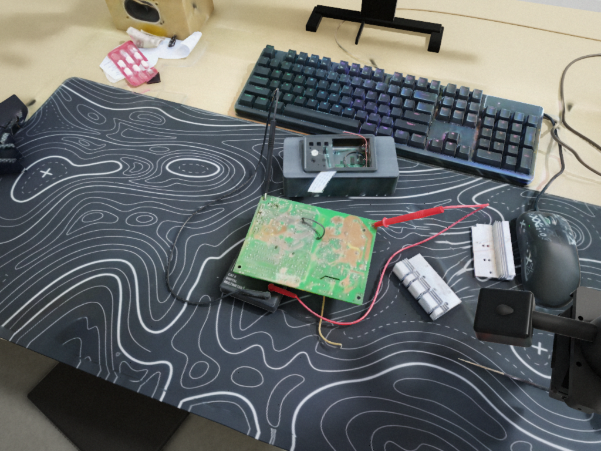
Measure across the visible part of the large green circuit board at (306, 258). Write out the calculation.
Physical size ≈ 14.5 cm
Endpoints: (243, 243), (368, 273)
Size in pixels = √((368 − 243)² + (273 − 243)²) = 129 px
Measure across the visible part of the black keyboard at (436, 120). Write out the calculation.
Physical size ≈ 43.4 cm
Endpoints: (250, 75), (538, 146)
Size in pixels = √((538 − 250)² + (146 − 75)²) = 297 px
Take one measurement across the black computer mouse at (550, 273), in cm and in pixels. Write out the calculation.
Physical size ≈ 12.1 cm
Endpoints: (543, 212), (554, 307)
Size in pixels = √((554 − 543)² + (307 − 212)²) = 96 px
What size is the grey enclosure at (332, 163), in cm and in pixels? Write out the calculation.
Physical size ≈ 15.1 cm
Endpoints: (282, 164), (397, 163)
Size in pixels = √((397 − 282)² + (164 − 163)²) = 115 px
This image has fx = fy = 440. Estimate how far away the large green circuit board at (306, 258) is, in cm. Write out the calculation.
Distance from the camera = focal length × physical size ÷ size in pixels = 440 × 14.5 ÷ 129 = 49.5 cm
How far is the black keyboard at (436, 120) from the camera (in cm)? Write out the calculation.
Distance from the camera = focal length × physical size ÷ size in pixels = 440 × 43.4 ÷ 297 = 64.3 cm
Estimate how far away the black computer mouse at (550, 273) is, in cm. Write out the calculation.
Distance from the camera = focal length × physical size ÷ size in pixels = 440 × 12.1 ÷ 96 = 55.5 cm
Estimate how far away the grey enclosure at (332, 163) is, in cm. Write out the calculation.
Distance from the camera = focal length × physical size ÷ size in pixels = 440 × 15.1 ÷ 115 = 57.8 cm
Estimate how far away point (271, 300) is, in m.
0.496
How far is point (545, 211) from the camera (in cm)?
58.3
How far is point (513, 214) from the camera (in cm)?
58.1
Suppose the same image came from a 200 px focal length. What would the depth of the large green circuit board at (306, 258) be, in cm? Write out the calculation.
Distance from the camera = focal length × physical size ÷ size in pixels = 200 × 14.5 ÷ 129 = 22.5 cm
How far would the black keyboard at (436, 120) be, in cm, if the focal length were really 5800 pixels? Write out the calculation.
Distance from the camera = focal length × physical size ÷ size in pixels = 5800 × 43.4 ÷ 297 = 847.5 cm
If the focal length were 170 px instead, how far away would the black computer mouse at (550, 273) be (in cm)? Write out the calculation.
Distance from the camera = focal length × physical size ÷ size in pixels = 170 × 12.1 ÷ 96 = 21.4 cm
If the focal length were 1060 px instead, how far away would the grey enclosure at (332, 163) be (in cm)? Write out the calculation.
Distance from the camera = focal length × physical size ÷ size in pixels = 1060 × 15.1 ÷ 115 = 139.2 cm
